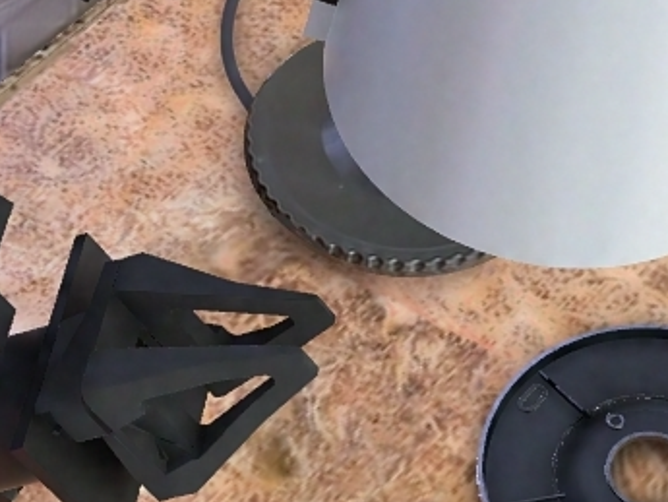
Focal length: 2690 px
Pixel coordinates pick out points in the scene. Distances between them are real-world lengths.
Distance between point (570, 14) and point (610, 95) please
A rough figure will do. about 4 cm
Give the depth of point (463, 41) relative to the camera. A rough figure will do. about 84 cm
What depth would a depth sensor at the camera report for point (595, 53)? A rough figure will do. about 82 cm
